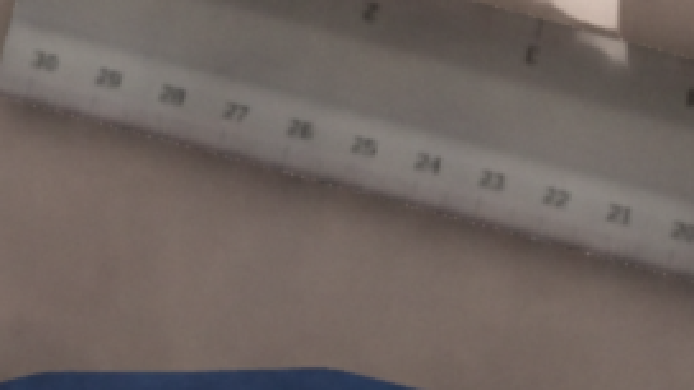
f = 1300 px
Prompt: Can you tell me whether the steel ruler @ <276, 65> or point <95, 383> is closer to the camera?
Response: point <95, 383>

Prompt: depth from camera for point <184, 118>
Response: approx. 19.5 centimetres

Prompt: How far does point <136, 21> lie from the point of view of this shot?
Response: approx. 19.4 centimetres

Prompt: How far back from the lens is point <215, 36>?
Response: approx. 19.5 centimetres

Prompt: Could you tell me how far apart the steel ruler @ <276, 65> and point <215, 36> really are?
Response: approx. 1.0 centimetres

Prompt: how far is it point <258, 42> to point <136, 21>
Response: approx. 1.9 centimetres

